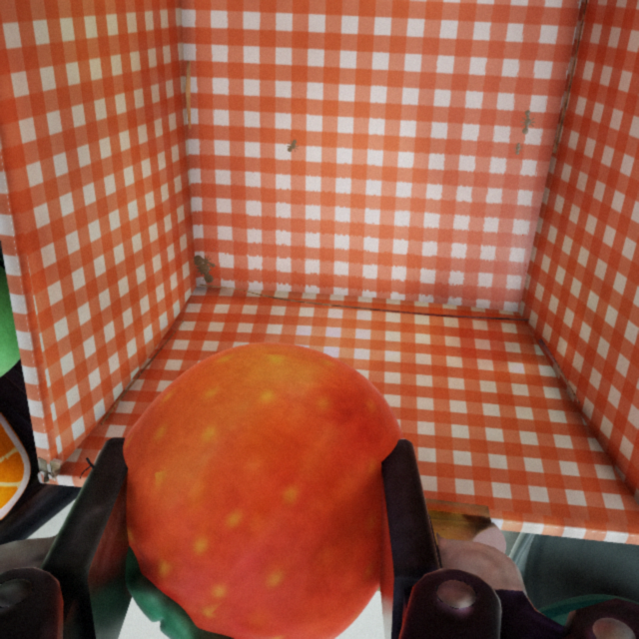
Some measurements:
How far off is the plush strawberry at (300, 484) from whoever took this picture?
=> 117mm.
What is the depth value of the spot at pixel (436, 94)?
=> 241mm.
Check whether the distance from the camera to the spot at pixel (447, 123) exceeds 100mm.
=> Yes.
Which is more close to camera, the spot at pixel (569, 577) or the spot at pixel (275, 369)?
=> The spot at pixel (275, 369).
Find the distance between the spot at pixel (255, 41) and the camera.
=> 239mm.
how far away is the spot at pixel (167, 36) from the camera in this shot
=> 231mm.
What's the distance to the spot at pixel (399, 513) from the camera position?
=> 113mm.
